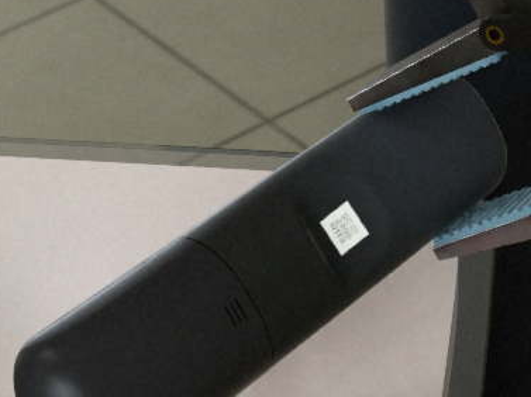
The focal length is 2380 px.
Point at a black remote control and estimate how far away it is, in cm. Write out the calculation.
Position in the image: (430, 154)
Edge pixels: (226, 203), (315, 332)
Span in pixels = sqrt((315 - 226)^2 + (332 - 203)^2) = 157 px
Real span ≈ 4.9 cm
Depth = focal length * real span / span in pixels = 2380 * 4.9 / 157 = 74.3 cm
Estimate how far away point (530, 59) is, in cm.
107.5
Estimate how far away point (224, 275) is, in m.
0.73
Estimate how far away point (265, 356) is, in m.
0.73
